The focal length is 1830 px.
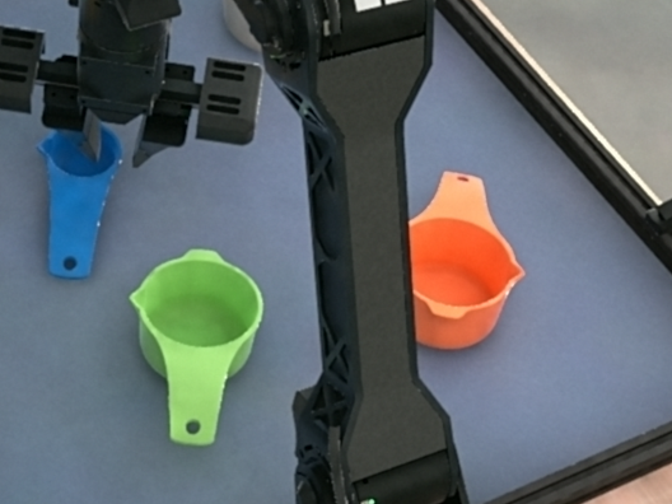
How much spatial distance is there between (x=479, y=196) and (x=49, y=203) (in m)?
0.302

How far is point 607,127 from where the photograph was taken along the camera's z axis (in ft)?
8.876

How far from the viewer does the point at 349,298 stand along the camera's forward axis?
0.920 metres

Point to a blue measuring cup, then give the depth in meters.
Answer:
(68, 178), 1.270 meters

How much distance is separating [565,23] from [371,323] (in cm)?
199.4

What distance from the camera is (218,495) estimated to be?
3.733 feet

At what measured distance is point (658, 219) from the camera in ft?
4.327

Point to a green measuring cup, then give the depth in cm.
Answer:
[205, 341], 121.8 cm

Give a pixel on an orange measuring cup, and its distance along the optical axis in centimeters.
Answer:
(465, 260), 128.3 centimeters

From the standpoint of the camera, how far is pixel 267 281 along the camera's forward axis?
1264mm

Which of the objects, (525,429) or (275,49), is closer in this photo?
(275,49)

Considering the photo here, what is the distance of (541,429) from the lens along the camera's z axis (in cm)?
120.9

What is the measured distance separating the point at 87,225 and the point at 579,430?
36.1 centimetres

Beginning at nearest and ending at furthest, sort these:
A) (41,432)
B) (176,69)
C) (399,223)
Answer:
(399,223), (41,432), (176,69)

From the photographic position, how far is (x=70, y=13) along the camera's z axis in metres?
1.424

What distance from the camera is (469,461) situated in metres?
1.183

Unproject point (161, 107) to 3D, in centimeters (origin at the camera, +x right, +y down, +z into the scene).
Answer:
(-11.6, -9.6, 121.3)

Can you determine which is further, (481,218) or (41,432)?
(481,218)

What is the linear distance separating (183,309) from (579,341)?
27.5cm

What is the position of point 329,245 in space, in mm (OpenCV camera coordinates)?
(-4, -4, 928)
